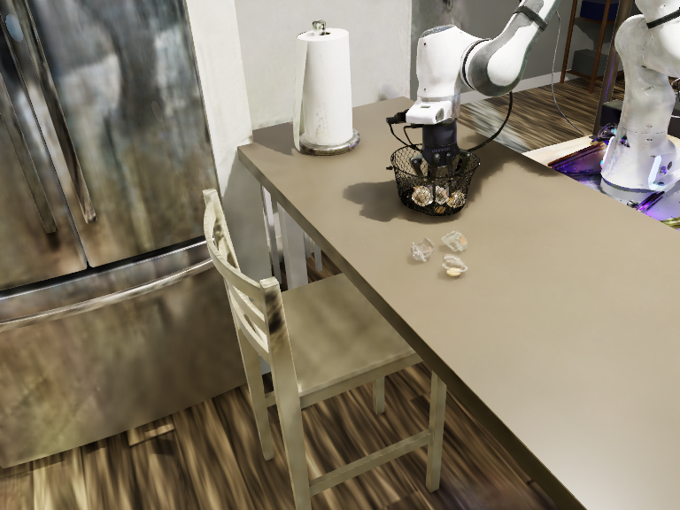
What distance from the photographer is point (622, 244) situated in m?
1.151

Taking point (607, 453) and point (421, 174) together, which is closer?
point (607, 453)

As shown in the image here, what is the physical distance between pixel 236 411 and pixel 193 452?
0.681 ft

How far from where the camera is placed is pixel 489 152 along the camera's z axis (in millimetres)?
1553

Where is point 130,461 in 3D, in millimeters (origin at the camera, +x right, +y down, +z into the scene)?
(-684, 675, 1874)

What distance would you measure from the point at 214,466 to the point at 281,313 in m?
0.989

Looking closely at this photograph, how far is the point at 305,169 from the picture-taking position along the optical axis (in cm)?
152.6

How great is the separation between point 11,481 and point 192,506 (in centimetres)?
61.5

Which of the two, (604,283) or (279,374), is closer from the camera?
(604,283)

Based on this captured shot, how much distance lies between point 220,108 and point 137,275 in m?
0.534

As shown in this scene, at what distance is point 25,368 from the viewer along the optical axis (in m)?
1.651

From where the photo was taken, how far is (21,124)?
134.3 cm

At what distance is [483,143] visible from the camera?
1.351 m

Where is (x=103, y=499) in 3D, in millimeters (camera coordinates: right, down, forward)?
(-727, 752, 1762)

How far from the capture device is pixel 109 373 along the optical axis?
5.805 ft

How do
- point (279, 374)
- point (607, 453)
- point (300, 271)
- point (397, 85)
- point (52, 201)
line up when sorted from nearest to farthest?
point (607, 453) < point (279, 374) < point (52, 201) < point (300, 271) < point (397, 85)

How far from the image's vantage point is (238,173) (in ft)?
5.666
